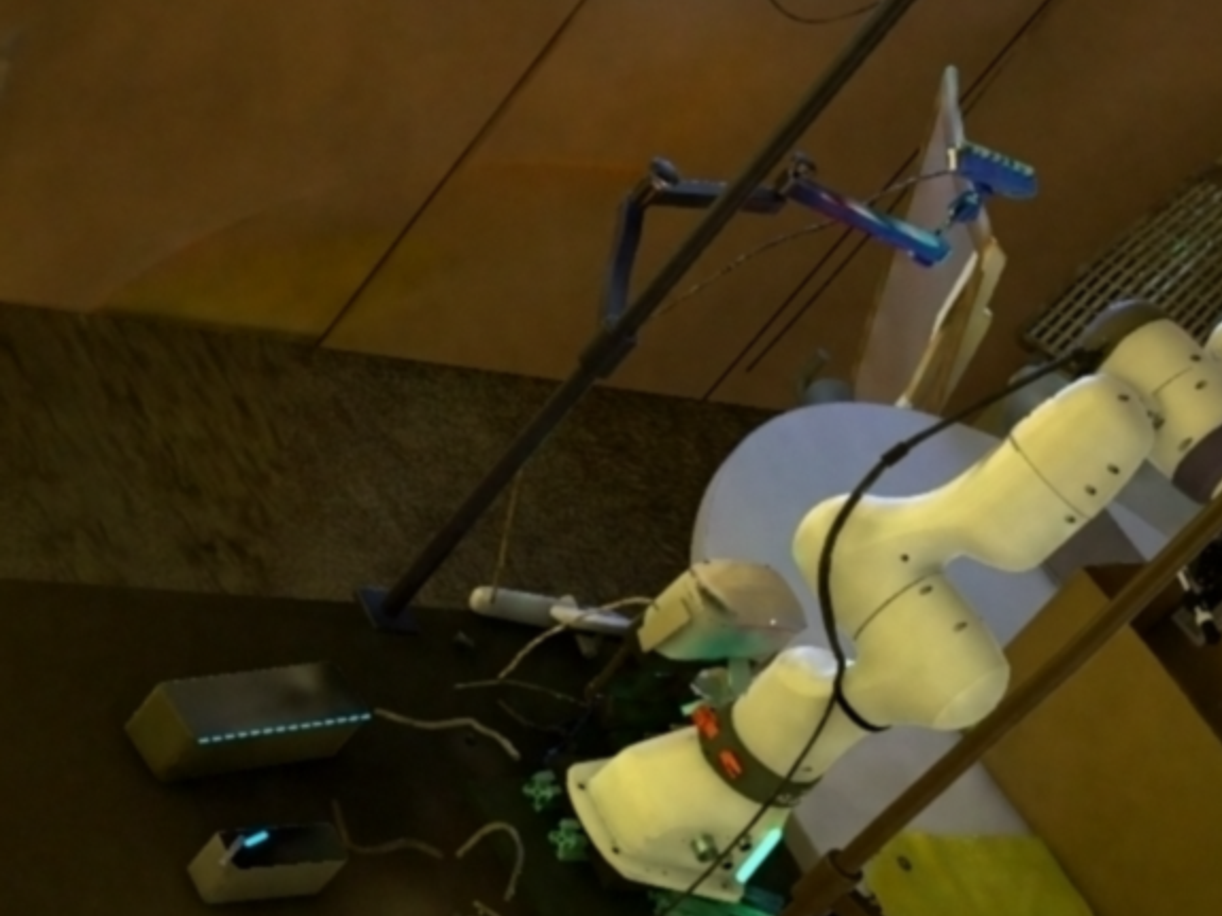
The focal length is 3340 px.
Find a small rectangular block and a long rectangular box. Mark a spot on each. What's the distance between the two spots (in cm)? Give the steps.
Small rectangular block: pixel (256, 870), depth ≈ 288.6 cm
Long rectangular box: pixel (209, 734), depth ≈ 294.5 cm
Difference across the image ≈ 12.5 cm
Depth difference = 294.5 - 288.6 = 5.9 cm
Straight-line distance = √(difference across the image² + depth difference²) = √(12.5² + 5.9²) = 13.8 cm
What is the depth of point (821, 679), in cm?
317.1
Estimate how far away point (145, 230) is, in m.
4.674
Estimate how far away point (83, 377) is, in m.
4.655
